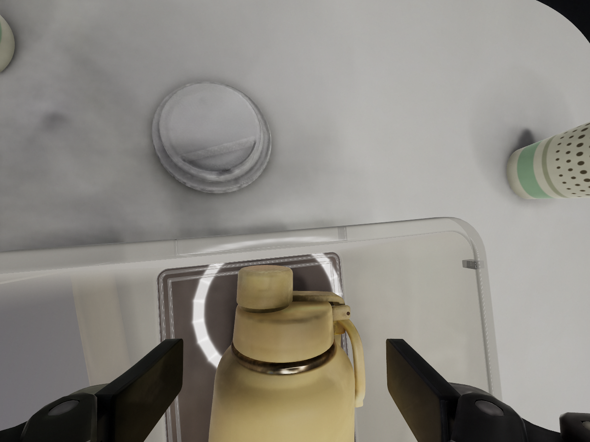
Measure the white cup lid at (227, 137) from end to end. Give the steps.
Actual span ≈ 9.2 cm
Endpoints: (152, 137), (271, 137)
Span in pixels = 271 - 152 = 119 px
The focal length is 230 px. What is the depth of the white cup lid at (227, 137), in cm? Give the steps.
Depth = focal length * actual span / span in pixels = 230 * 9.2 / 119 = 17.8 cm
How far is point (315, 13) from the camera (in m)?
0.219
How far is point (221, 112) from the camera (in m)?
0.177
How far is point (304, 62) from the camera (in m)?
0.214
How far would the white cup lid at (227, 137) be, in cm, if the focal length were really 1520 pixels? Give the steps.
Depth = focal length * actual span / span in pixels = 1520 * 9.2 / 119 = 117.5 cm
